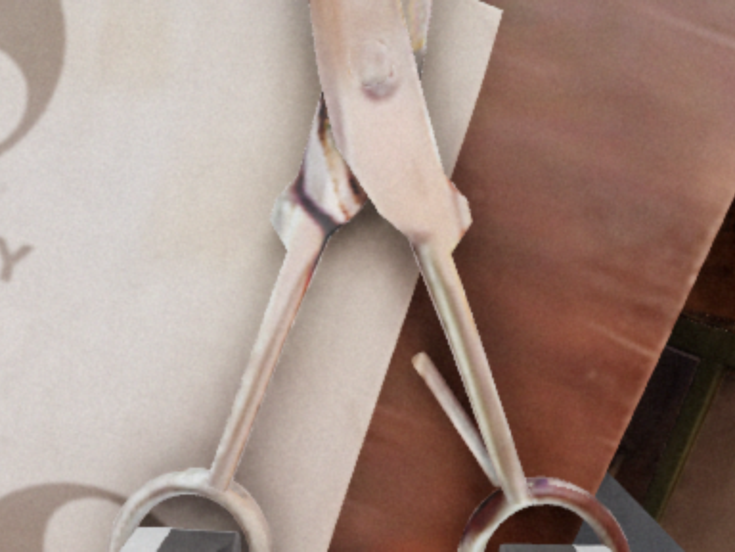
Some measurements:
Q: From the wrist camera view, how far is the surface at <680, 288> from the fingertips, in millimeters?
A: ~64 millimetres.
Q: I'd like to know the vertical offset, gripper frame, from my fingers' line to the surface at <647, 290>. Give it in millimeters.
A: Up by 43 millimetres.
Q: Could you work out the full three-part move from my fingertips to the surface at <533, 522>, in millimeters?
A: Right by 26 millimetres, then up by 6 millimetres, then forward by 5 millimetres.
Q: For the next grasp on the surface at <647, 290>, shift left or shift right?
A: Right.
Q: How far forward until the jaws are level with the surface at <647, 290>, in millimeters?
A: ~6 millimetres.
